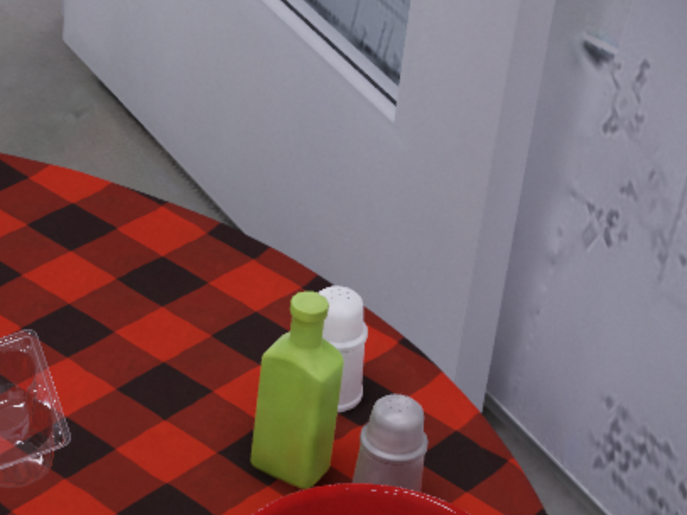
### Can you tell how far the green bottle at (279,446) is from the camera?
4.5 ft

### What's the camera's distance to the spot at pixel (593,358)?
8.1 ft

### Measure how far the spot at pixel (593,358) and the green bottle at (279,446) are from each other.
3.7 ft

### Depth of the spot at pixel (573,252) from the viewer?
8.1 ft

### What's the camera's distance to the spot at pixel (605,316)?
8.0 ft

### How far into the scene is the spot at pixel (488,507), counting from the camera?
4.6 ft

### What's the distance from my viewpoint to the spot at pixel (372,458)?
4.4 ft

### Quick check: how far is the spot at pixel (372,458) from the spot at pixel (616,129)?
3.6 ft

